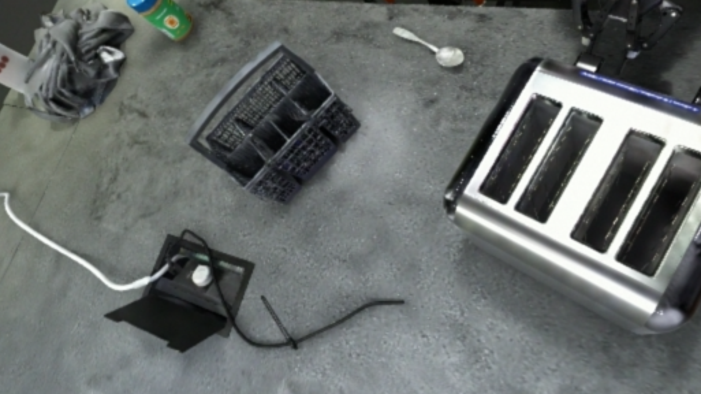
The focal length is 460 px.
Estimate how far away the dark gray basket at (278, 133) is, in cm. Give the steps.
Actual span ≈ 23.1 cm
Edges: (228, 174), (320, 76)
Span in pixels = √((320 − 228)² + (174 − 76)²) = 134 px
Distance = focal length × actual span / span in pixels = 460 × 23.1 / 134 = 79.3 cm
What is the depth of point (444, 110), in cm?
80.0
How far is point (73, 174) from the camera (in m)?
1.100
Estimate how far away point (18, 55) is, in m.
1.207
